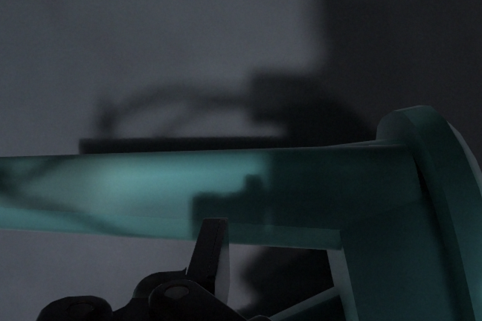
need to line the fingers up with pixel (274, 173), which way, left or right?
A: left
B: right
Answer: A
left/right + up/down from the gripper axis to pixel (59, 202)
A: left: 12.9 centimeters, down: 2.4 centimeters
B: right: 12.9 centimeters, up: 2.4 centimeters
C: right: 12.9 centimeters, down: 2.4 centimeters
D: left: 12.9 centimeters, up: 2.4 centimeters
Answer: A
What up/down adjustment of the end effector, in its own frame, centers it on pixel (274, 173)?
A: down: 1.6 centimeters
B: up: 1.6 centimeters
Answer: A
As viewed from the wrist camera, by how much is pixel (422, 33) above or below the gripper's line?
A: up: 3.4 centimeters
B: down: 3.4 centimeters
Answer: A
